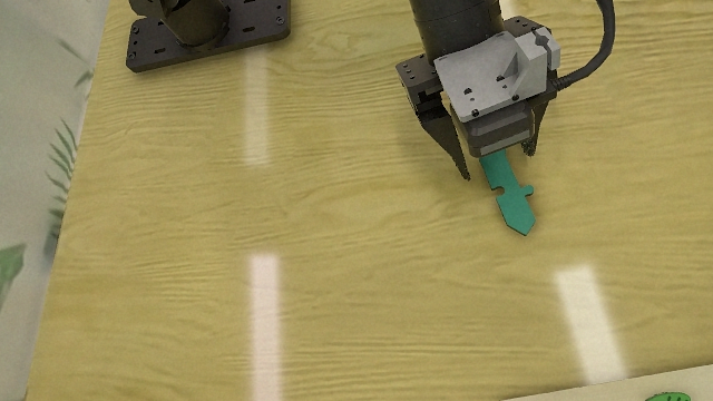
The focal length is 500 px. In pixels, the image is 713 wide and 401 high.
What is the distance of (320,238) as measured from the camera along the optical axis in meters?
0.45

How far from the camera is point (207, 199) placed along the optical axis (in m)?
0.50

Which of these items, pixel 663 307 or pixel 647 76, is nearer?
pixel 663 307

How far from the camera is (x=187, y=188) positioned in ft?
1.66

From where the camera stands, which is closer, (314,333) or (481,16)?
(481,16)

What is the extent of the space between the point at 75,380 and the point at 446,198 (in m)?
0.38

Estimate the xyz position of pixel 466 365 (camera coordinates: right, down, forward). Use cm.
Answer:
(8.4, 12.6, 38.0)

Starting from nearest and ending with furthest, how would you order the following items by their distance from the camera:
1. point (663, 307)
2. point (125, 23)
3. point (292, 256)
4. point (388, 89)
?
1. point (663, 307)
2. point (292, 256)
3. point (388, 89)
4. point (125, 23)

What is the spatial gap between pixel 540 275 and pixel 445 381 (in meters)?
0.11

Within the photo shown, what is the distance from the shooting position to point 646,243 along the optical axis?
375 millimetres

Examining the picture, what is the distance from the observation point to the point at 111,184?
536mm

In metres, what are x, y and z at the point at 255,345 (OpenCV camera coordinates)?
(-0.087, 0.126, 0.430)

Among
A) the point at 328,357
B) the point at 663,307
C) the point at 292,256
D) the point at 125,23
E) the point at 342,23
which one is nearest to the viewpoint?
the point at 663,307

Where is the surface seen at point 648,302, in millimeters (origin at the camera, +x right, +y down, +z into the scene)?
(212, 74, 361)

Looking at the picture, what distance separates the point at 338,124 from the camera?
0.48 m

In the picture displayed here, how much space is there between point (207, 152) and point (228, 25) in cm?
14.7

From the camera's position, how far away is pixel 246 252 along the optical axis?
0.46m

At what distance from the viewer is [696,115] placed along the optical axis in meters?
0.40

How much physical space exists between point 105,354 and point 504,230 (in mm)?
381

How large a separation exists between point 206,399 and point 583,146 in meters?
0.38

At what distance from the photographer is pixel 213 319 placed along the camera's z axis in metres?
0.45

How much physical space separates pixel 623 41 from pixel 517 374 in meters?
0.30

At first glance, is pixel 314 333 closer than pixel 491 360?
No
